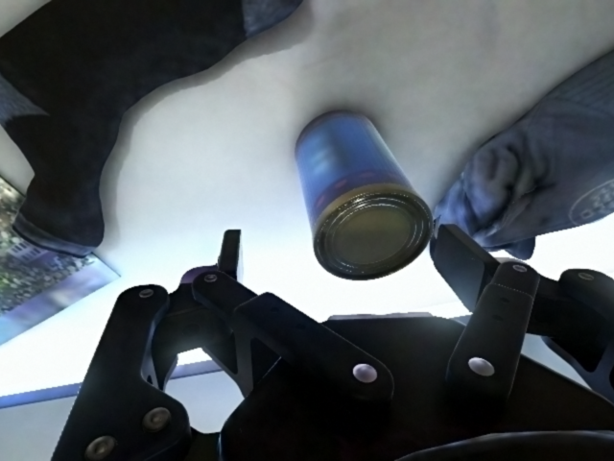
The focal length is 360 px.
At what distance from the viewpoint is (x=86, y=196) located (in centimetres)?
27.6

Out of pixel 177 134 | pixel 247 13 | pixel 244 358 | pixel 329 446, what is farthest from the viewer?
pixel 177 134

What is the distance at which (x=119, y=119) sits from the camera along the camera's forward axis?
25.4 cm

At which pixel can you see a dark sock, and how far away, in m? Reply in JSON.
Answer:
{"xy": [54, 54], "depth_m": 0.217}

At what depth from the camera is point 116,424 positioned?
0.066 meters

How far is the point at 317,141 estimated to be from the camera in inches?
10.34

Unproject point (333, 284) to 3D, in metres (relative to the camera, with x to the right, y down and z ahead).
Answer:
(0.030, 0.063, 0.424)

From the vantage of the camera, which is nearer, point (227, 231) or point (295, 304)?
point (227, 231)

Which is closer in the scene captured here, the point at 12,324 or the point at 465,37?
the point at 465,37

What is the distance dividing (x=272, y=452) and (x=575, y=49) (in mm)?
350

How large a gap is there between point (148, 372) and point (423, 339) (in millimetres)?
69

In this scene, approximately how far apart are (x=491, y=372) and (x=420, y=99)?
0.259 meters

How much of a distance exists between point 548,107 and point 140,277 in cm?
40.6

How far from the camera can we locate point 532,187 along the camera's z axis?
0.297m

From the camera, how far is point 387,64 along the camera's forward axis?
0.270m

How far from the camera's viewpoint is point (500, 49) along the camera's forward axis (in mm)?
275

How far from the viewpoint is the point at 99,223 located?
0.301 meters

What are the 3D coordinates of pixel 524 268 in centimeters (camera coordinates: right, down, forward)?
(7.0, 1.2, 12.0)
